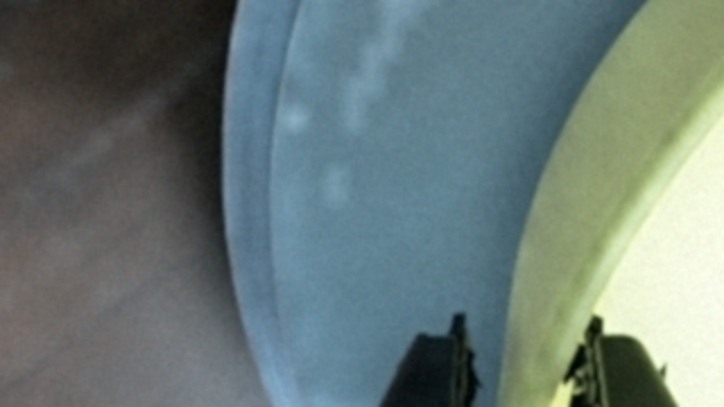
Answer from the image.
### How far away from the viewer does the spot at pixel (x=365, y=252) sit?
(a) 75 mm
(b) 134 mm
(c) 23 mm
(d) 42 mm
b

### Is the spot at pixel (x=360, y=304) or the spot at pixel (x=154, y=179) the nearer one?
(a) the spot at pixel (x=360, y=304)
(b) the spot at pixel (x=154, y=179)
a

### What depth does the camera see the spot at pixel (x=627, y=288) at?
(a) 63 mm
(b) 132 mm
b

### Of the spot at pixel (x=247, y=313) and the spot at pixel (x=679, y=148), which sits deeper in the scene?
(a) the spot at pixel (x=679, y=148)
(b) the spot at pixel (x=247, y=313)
b

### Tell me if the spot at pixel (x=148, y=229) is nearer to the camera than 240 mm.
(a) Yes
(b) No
a

